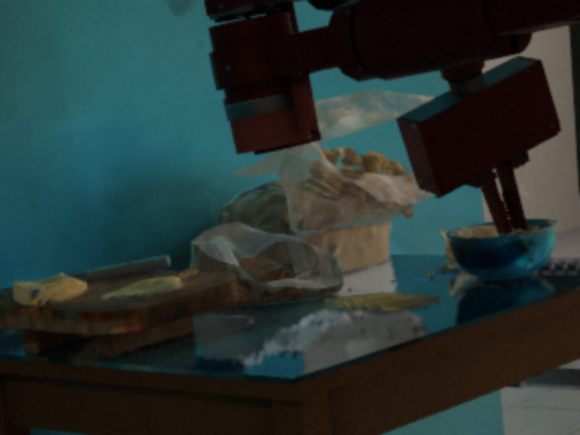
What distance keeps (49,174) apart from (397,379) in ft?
1.779

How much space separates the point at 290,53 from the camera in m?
1.474

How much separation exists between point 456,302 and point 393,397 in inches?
7.94

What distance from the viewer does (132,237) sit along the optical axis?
2.097m

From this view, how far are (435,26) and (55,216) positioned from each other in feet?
2.471

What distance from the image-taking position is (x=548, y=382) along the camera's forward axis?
3835 mm

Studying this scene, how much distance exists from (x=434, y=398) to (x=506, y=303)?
5.68 inches

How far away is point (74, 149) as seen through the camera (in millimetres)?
2028

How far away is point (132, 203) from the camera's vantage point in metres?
2.097

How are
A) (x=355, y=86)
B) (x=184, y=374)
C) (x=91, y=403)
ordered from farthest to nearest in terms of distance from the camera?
(x=355, y=86) > (x=91, y=403) > (x=184, y=374)

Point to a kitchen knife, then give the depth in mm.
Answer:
(134, 265), 1848 mm

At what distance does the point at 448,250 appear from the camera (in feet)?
6.727

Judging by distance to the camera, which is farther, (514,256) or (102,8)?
(102,8)

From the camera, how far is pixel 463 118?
185.4 centimetres

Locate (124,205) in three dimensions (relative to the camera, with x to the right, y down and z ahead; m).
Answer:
(-0.192, -0.014, 2.087)

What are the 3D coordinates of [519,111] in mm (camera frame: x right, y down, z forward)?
(240, -110, 1884)

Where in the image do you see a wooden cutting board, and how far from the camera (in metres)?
(144, 318), 1.659 metres

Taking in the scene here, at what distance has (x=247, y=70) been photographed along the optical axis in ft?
4.887

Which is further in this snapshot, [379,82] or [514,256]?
[379,82]
